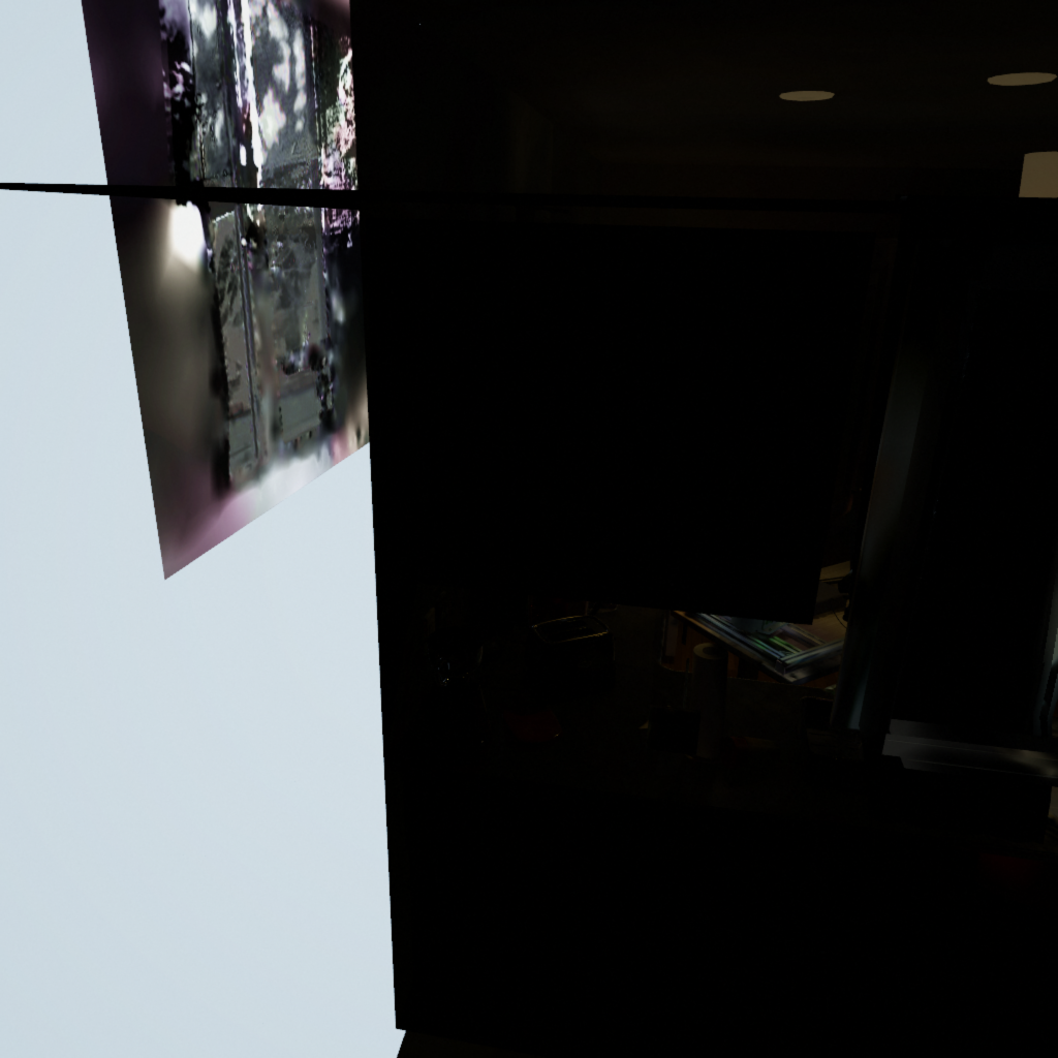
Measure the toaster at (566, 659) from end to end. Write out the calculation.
Physical size ~ 26.3 cm
Edge pixels: (524, 659), (615, 659)
Size in pixels = 615 - 524 = 91 px
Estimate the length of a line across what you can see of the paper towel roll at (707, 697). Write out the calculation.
Physical size ~ 29.0 cm
Edge pixels: (704, 757), (711, 643)
Size in pixels = sqrt((711 - 704)**2 + (757 - 643)**2) = 114 px
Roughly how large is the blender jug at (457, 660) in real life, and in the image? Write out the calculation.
Physical size ~ 15.1 cm
Edge pixels: (453, 626), (460, 684)
Size in pixels = sqrt((460 - 453)**2 + (684 - 626)**2) = 58 px
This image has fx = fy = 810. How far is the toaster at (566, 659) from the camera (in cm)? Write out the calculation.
Distance from the camera = focal length * physical size / size in pixels = 810 * 26.3 / 91 = 234.1 cm
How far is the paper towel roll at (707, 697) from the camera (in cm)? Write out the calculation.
Distance from the camera = focal length * physical size / size in pixels = 810 * 29.0 / 114 = 206.1 cm
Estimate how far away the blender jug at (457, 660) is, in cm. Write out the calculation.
Distance from the camera = focal length * physical size / size in pixels = 810 * 15.1 / 58 = 210.9 cm
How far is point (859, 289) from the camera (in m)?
1.457
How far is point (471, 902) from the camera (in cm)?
222.4
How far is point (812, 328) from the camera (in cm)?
149.3
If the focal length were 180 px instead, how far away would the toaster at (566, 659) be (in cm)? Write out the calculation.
Distance from the camera = focal length * physical size / size in pixels = 180 * 26.3 / 91 = 52.0 cm
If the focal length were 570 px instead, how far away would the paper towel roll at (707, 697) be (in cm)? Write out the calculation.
Distance from the camera = focal length * physical size / size in pixels = 570 * 29.0 / 114 = 145.0 cm
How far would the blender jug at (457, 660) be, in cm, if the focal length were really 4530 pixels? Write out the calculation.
Distance from the camera = focal length * physical size / size in pixels = 4530 * 15.1 / 58 = 1179.4 cm
